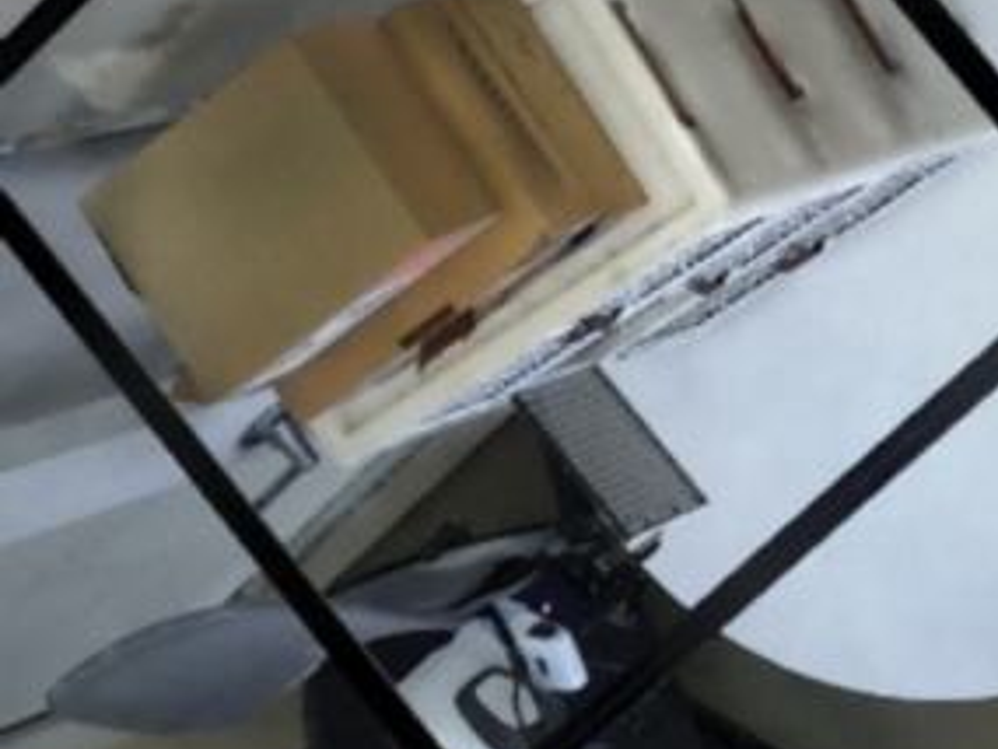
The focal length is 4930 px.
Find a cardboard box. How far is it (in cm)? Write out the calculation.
Position in the image: (271, 183)
Opposite edges: (147, 310), (430, 98)
Size in the image = sqrt((430 - 147)**2 + (310 - 98)**2) = 354 px
True size ~ 30.4 cm
Distance = focal length * true size / size in the image = 4930 * 30.4 / 354 = 423.4 cm
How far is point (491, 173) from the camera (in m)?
4.279
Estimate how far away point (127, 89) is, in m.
4.376
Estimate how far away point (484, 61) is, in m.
4.355
